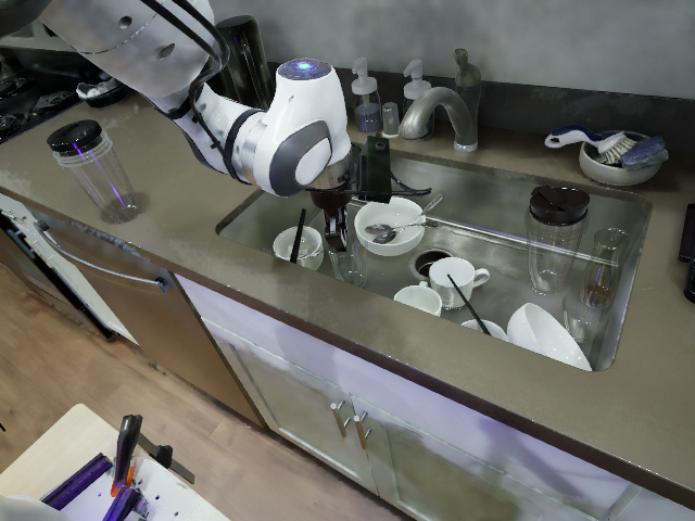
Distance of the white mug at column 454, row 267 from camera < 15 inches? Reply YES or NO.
NO

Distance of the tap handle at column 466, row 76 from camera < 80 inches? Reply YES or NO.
YES

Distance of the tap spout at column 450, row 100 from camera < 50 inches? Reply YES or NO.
YES

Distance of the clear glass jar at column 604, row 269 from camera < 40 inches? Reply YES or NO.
YES

